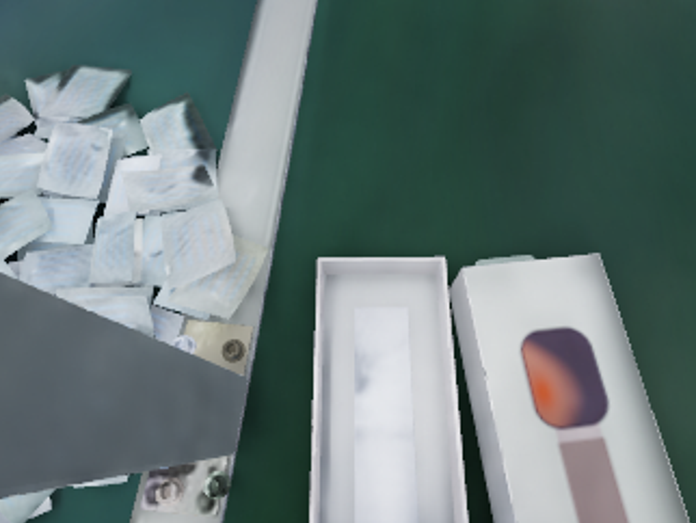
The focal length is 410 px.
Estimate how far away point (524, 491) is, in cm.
17.9
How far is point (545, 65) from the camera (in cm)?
31.5
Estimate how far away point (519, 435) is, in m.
0.187
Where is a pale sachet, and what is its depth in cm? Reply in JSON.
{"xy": [65, 167], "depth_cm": 25.5}
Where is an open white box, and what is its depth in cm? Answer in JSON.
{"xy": [418, 480], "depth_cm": 20.2}
